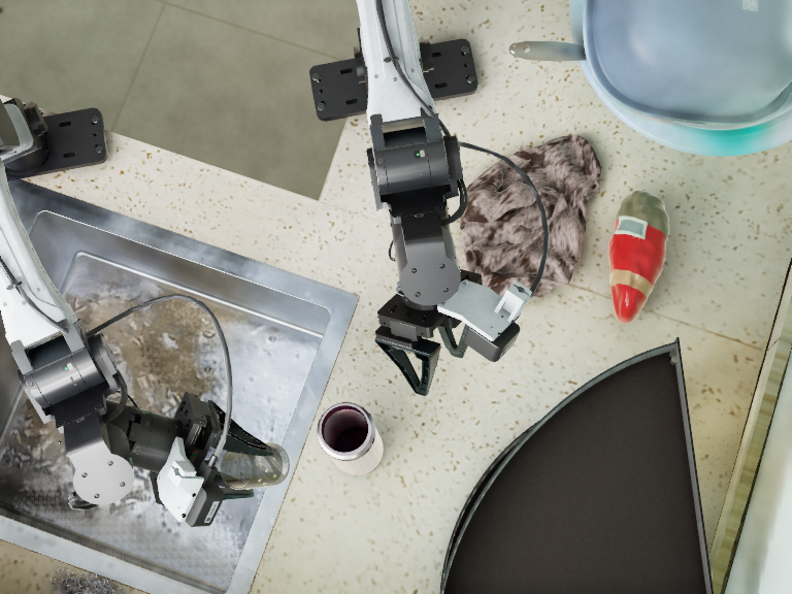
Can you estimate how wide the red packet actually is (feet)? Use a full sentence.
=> Edge to edge, the red packet spans 0.2 feet.
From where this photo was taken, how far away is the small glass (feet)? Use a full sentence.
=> The distance between the lens and the small glass is 5.3 feet.
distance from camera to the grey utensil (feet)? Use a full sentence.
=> The camera is separated from the grey utensil by 5.8 feet.
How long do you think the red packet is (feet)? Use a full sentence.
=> The actual length of the red packet is close to 0.5 feet.
